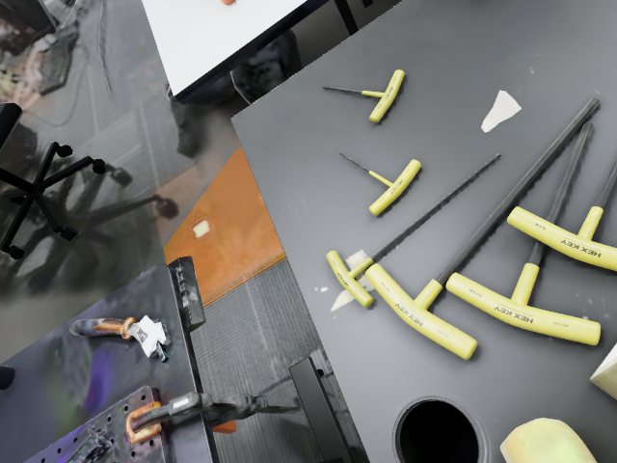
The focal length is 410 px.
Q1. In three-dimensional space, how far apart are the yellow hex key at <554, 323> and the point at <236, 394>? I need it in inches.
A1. 13.9 in

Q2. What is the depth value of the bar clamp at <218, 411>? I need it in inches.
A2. 18.9 in

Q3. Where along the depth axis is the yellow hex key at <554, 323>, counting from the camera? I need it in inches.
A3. 13.4 in

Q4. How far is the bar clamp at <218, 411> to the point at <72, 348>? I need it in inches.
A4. 9.6 in

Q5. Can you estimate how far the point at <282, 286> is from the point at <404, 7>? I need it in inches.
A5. 37.6 in

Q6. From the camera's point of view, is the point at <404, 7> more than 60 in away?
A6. no

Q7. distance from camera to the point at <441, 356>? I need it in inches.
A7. 15.3 in

